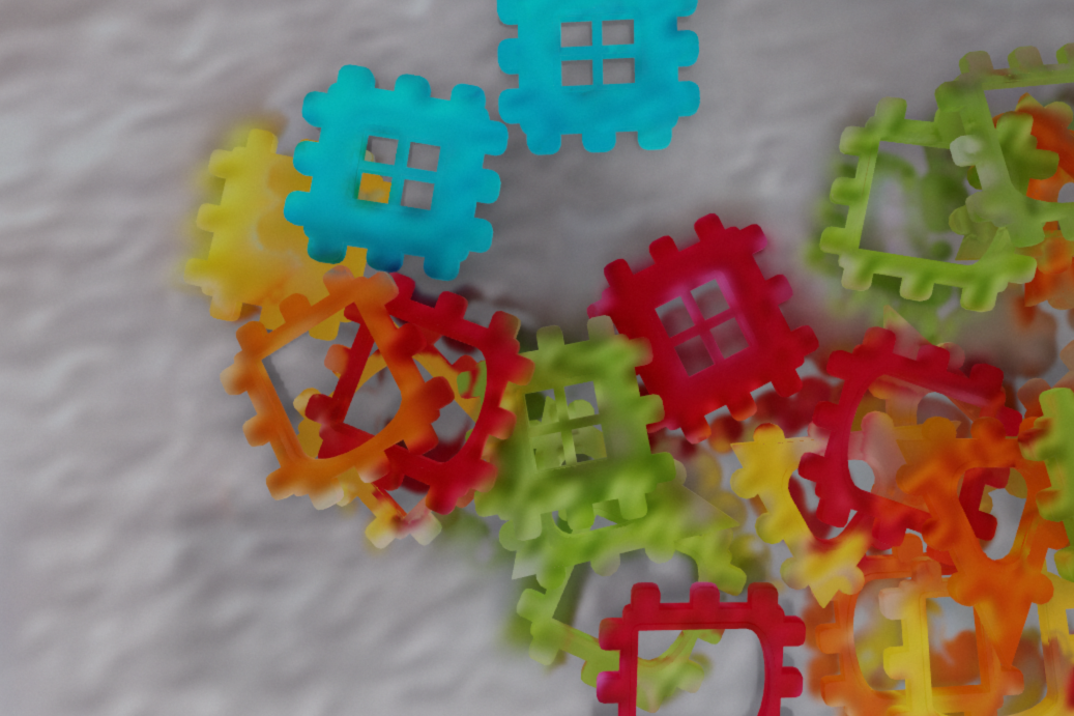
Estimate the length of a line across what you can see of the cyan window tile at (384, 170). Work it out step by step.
Actual span ≈ 5.6 cm
Edge pixels: (293, 156), (500, 189)
Apparent span = sqrt((500 - 293)^2 + (189 - 156)^2) = 210 px
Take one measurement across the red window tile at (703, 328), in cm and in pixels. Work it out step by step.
Actual span ≈ 5.5 cm
Edge pixels: (657, 238), (748, 417)
Apparent span = sqrt((748 - 657)^2 + (417 - 238)^2) = 201 px
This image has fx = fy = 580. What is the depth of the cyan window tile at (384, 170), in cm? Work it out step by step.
Depth = focal length * actual span / apparent span = 580 * 5.6 / 210 = 15.5 cm
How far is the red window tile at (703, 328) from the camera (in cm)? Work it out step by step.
Depth = focal length * actual span / apparent span = 580 * 5.5 / 201 = 15.9 cm
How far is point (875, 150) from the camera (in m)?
0.158
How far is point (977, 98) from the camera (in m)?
0.151
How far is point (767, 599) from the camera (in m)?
0.152
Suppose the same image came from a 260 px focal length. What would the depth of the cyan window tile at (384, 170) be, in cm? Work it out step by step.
Depth = focal length * actual span / apparent span = 260 * 5.6 / 210 = 6.9 cm
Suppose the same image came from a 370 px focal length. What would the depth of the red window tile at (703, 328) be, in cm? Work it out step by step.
Depth = focal length * actual span / apparent span = 370 * 5.5 / 201 = 10.1 cm
